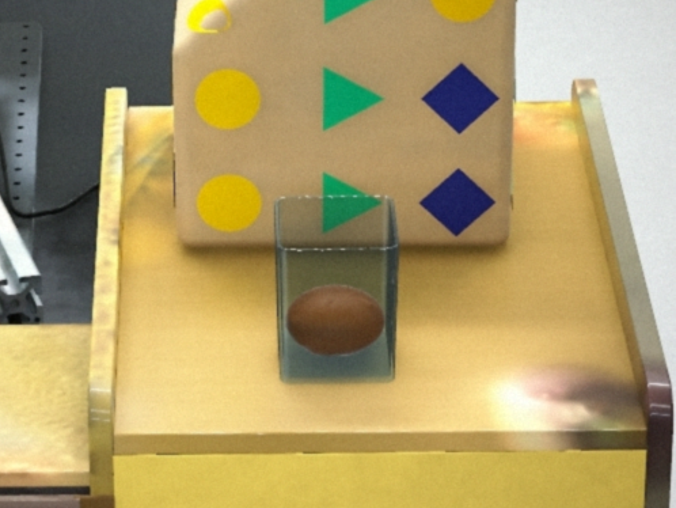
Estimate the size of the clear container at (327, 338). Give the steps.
Real size ≈ 9.6 cm
Opposite edges: (336, 195), (336, 384)
Size in pixels = 384 - 195 = 189 px
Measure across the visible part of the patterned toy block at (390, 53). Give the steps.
Real size ≈ 17.8 cm
Opposite edges: (171, 53), (514, 53)
Size in pixels = 514 - 171 = 343 px
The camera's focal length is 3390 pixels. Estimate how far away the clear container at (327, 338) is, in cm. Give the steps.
Distance = focal length · real size / size in pixels = 3390 · 9.6 / 189 = 172.2 cm
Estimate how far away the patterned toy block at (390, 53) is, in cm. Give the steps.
Distance = focal length · real size / size in pixels = 3390 · 17.8 / 343 = 175.9 cm
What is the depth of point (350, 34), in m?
1.76
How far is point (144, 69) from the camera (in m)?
2.79
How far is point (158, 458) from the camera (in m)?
1.66
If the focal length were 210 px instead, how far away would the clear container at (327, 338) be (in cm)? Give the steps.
Distance = focal length · real size / size in pixels = 210 · 9.6 / 189 = 10.7 cm
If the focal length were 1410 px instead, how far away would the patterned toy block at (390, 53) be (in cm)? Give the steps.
Distance = focal length · real size / size in pixels = 1410 · 17.8 / 343 = 73.2 cm
